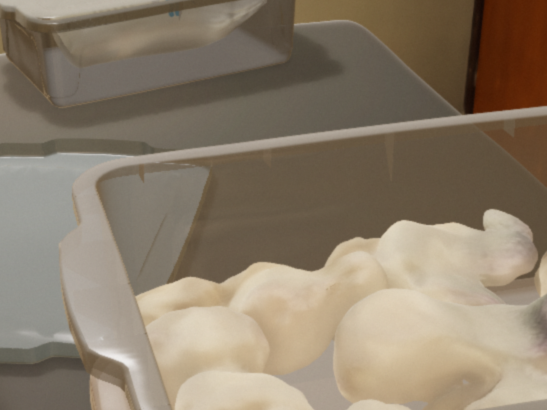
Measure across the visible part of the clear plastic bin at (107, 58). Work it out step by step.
Actual span ≈ 37.6 cm
Opposite edges: (13, 64), (292, 37)
Span in pixels = √((292 - 13)² + (64 - 37)²) = 280 px
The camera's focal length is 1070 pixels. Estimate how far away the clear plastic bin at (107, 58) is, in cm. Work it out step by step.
Distance = focal length · actual span / span in pixels = 1070 · 37.6 / 280 = 143.7 cm
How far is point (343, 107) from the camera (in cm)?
130.6
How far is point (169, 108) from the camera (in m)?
1.339
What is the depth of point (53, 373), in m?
0.856
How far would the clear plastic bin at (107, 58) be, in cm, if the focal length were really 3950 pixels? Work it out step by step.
Distance = focal length · actual span / span in pixels = 3950 · 37.6 / 280 = 530.4 cm
